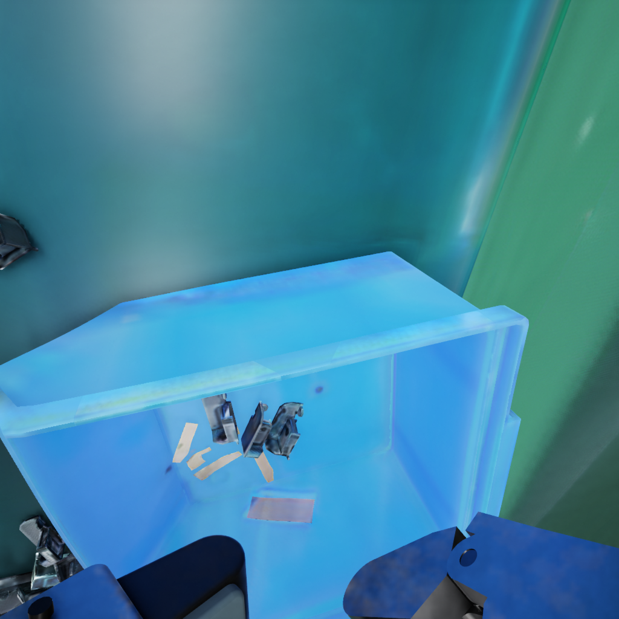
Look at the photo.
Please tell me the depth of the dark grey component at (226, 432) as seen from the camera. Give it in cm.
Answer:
15.8 cm
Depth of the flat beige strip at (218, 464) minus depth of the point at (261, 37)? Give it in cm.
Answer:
6.2 cm
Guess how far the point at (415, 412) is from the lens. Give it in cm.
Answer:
16.3 cm
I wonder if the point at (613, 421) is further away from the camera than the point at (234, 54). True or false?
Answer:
true
